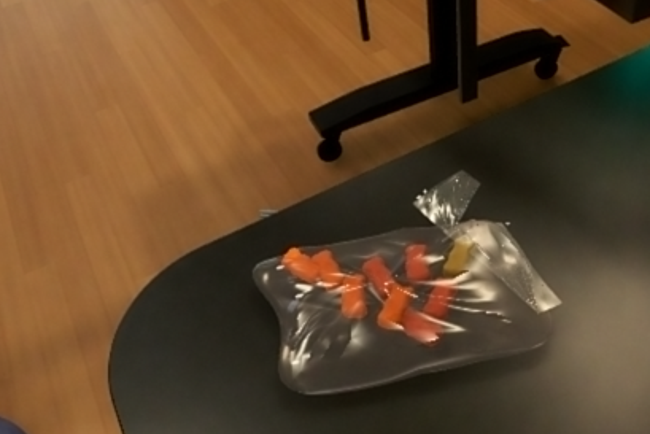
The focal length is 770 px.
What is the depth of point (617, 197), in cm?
46.0
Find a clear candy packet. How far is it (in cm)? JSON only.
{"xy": [377, 339], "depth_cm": 38.0}
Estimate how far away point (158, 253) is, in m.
1.429
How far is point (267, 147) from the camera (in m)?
1.633
